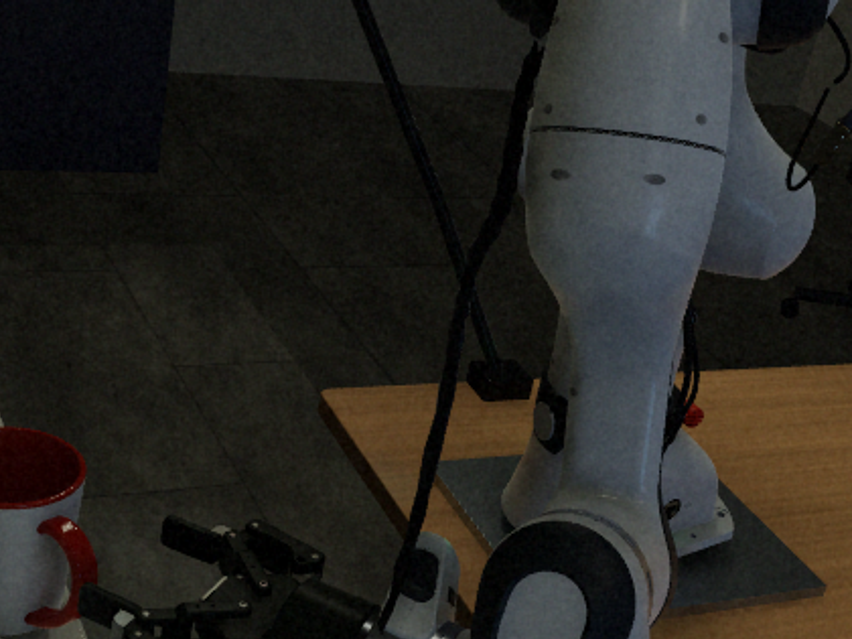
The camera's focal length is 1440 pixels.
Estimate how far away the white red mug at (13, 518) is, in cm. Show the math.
Actual span ≈ 13.5 cm
Opposite edges: (6, 426), (22, 632)
Span in pixels = √((22 - 6)² + (632 - 426)²) = 207 px
Depth = focal length · actual span / span in pixels = 1440 · 13.5 / 207 = 93.9 cm
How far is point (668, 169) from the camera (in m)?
0.756
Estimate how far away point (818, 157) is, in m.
0.970
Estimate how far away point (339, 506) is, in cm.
279.8
